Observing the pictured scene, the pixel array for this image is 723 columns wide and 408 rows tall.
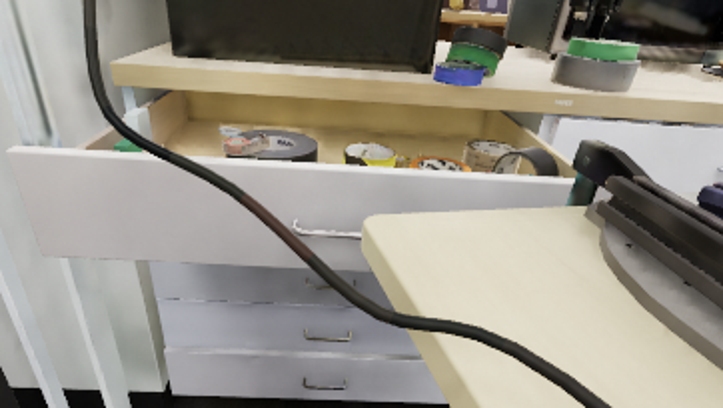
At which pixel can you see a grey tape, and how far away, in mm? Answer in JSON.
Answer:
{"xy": [570, 65], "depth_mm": 861}

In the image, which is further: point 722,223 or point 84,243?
point 84,243

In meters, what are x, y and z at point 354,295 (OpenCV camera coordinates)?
(-0.003, 0.032, 0.145)

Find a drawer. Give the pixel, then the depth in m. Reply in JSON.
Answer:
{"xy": [384, 369], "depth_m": 1.030}

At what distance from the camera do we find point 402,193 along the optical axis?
54.0 cm

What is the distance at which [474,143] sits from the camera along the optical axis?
880 mm

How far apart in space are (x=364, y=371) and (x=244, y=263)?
0.590 metres

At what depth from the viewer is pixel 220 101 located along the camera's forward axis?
1.016m

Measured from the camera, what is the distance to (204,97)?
1011mm

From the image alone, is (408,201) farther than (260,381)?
No

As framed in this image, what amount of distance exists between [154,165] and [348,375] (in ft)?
2.392

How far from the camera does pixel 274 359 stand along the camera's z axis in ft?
3.275

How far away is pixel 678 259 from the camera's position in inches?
9.07

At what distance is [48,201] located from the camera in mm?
518

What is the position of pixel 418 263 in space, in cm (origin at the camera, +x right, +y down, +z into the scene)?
(3.0, 3.5, 24.1)

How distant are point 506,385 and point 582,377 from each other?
0.107ft

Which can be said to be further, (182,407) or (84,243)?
(182,407)

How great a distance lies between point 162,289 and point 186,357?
0.623ft

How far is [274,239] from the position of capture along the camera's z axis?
55.5 centimetres
